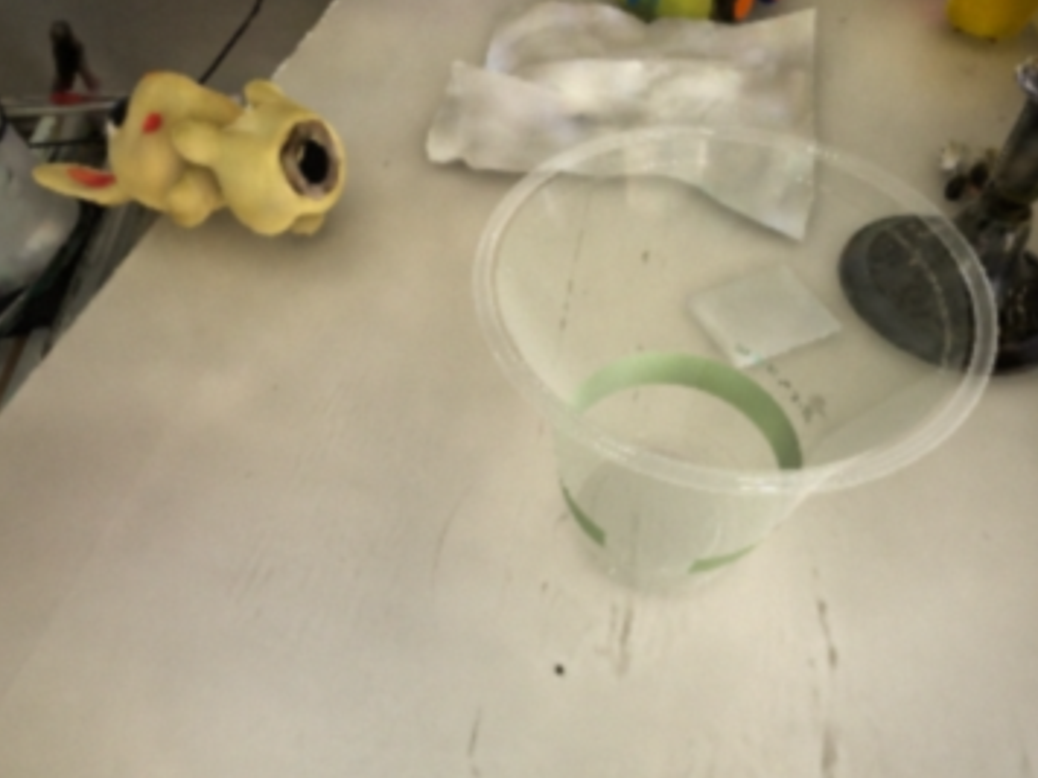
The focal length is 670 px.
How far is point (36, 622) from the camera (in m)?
0.187
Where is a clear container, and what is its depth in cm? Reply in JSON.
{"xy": [742, 330], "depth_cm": 18.3}
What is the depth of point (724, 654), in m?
0.189
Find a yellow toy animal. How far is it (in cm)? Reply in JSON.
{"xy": [272, 147], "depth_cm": 24.2}
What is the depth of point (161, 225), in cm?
28.7
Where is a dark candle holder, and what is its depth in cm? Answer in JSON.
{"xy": [1033, 147], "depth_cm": 21.9}
